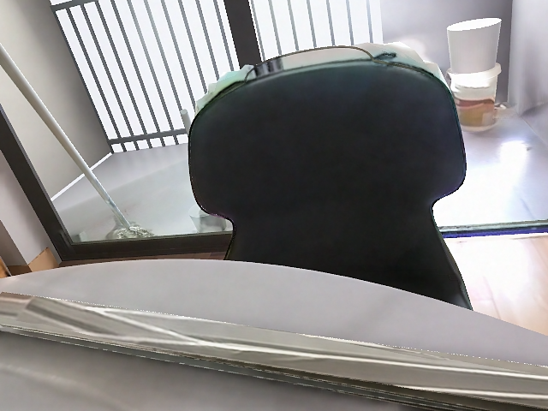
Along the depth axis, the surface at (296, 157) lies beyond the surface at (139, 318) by 43.5 cm.
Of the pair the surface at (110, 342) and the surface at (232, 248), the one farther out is the surface at (232, 248).
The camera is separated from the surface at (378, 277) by 78.9 cm.
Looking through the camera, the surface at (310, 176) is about 79.5 cm away.
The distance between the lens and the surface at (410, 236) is 77.6 cm.
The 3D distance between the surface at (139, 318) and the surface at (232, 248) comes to 50.1 cm.
